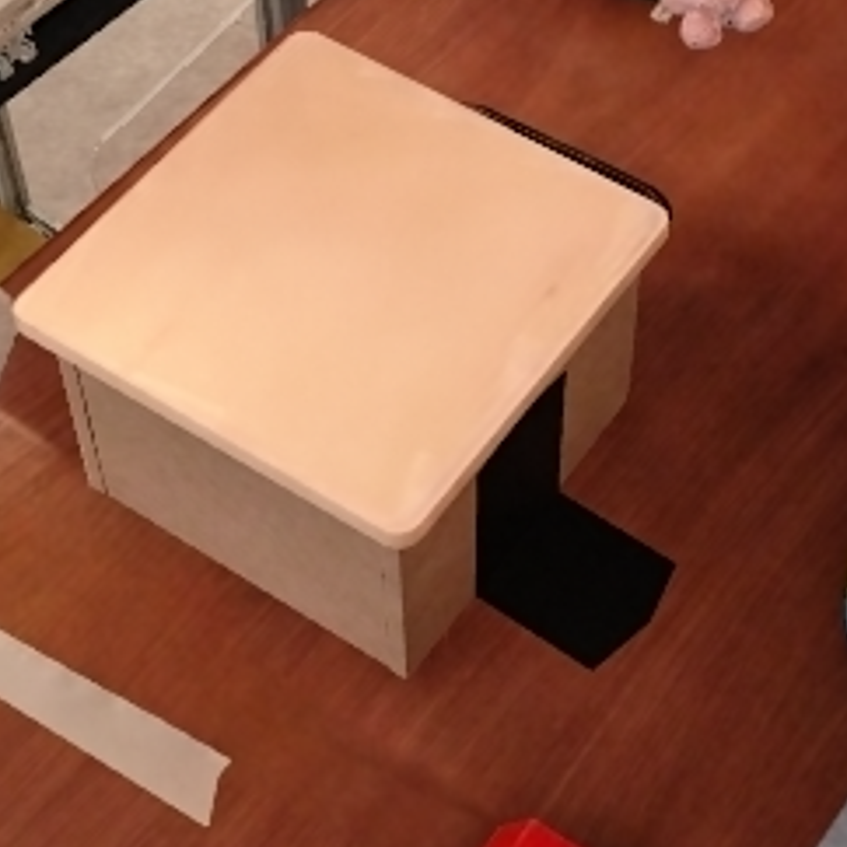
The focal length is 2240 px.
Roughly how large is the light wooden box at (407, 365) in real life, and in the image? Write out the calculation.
Actual span ≈ 17.8 cm
Endpoints: (126, 192), (573, 468)
Span in pixels = √((573 − 126)² + (468 − 192)²) = 525 px
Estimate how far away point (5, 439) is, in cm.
78.7
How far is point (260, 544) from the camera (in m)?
0.73
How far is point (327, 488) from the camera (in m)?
0.66
